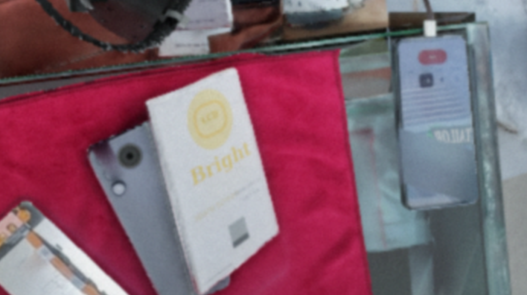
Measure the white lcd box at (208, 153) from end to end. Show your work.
Actual span: about 17.9 cm
Edges: (190, 84), (238, 267)
Span in the image = sqrt((238 - 190)^2 + (267 - 84)^2) = 189 px
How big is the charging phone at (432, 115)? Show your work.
Actual span: about 17.5 cm
Edges: (426, 36), (440, 206)
Span in the image = sqrt((440 - 426)^2 + (206 - 36)^2) = 171 px
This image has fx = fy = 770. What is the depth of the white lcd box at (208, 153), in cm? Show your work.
Depth = focal length * actual span / span in the image = 770 * 17.9 / 189 = 72.9 cm
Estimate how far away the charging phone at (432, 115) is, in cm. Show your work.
Depth = focal length * actual span / span in the image = 770 * 17.5 / 171 = 78.8 cm
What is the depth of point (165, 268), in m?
0.73
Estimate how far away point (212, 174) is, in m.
0.73
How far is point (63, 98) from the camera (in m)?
0.72
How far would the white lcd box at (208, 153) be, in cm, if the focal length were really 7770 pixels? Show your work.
Depth = focal length * actual span / span in the image = 7770 * 17.9 / 189 = 735.9 cm
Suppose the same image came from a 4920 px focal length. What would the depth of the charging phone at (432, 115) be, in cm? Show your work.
Depth = focal length * actual span / span in the image = 4920 * 17.5 / 171 = 503.5 cm
